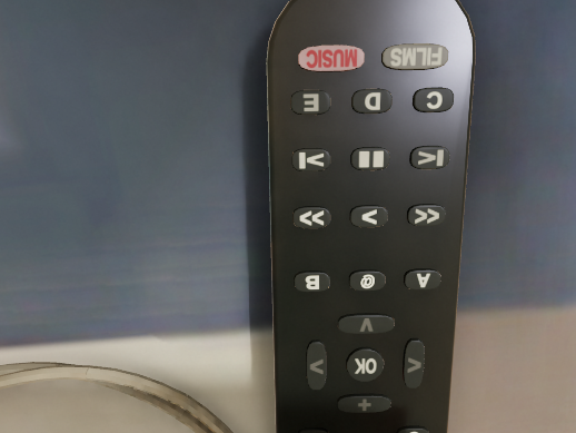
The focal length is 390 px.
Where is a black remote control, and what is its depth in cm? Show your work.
Position in the image: (353, 275)
Opposite edges: (272, 303), (456, 303)
Apparent size = 456 - 272 = 184 px
Real size ≈ 5.1 cm
Depth = focal length * real size / apparent size = 390 * 5.1 / 184 = 10.8 cm
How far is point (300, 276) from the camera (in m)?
0.11
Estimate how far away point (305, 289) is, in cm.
10.7
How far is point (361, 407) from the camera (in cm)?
11.5
